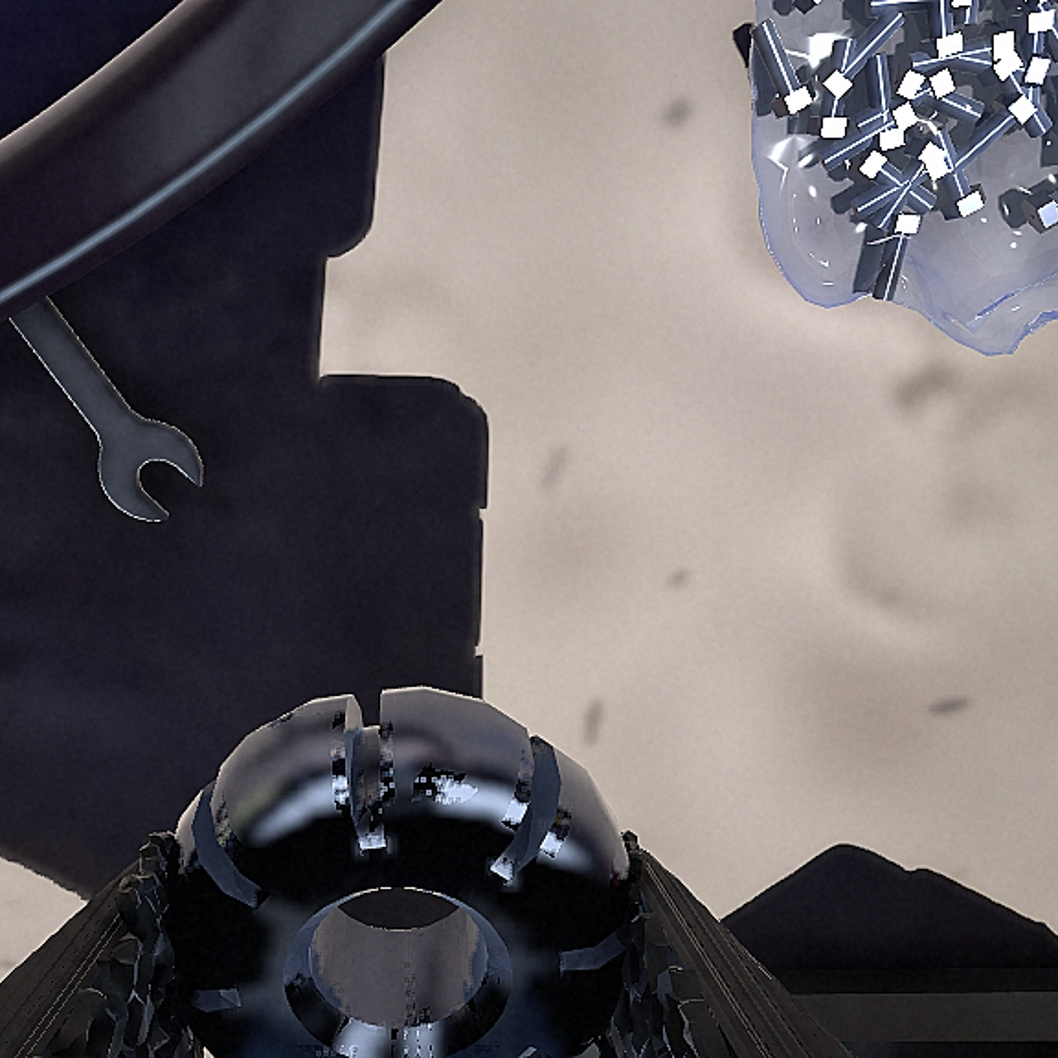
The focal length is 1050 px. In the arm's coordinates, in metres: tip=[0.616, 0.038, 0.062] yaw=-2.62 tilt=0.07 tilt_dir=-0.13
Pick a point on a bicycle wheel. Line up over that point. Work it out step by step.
Bicycle wheel: at (182, 103)
Going straight down, the gripper lands at: (435, 543)
Gap right in the picture ≈ -0.025 m
Gap up in the picture ≈ 0.067 m
Picture right, in the arm's axes = (cos(yaw), sin(yaw)) = (cos(-2.62), sin(-2.62)) = (-0.867, -0.498)
Picture up, in the arm's axes = (-sin(yaw), cos(yaw)) = (0.498, -0.867)
Move = gap right × picture right + gap up × picture up = -0.025 × (-0.867, -0.498) + 0.067 × (0.498, -0.867) = (0.055, -0.046) m
Goal = tip + move = (0.616, 0.038) + (0.055, -0.046) = (0.671, -0.008) m
Distance to move = √(0.055² + (-0.046)²) = 0.072 m
Lined up before the move (within 0.02 m)? 0.072 ≥ 0.02, so no
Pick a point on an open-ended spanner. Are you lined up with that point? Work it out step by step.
Open-ended spanner: at (131, 430)
Going straight down, the gripper lands at: (435, 543)
Gap right in the picture ≈ -0.047 m
Gap up in the picture ≈ 0.020 m
Picture right, in the arm's axes = (cos(yaw), sin(yaw)) = (cos(-2.62), sin(-2.62)) = (-0.867, -0.498)
Picture up, in the arm's axes = (-sin(yaw), cos(yaw)) = (0.498, -0.867)
Move = gap right × picture right + gap up × picture up = -0.047 × (-0.867, -0.498) + 0.020 × (0.498, -0.867) = (0.051, 0.006) m
Goal = tip + move = (0.616, 0.038) + (0.051, 0.006) = (0.667, 0.044) m
Distance to move = √(0.051² + 0.006²) = 0.051 m
Lined up (within 0.02 m)? 0.051 ≥ 0.02, so no
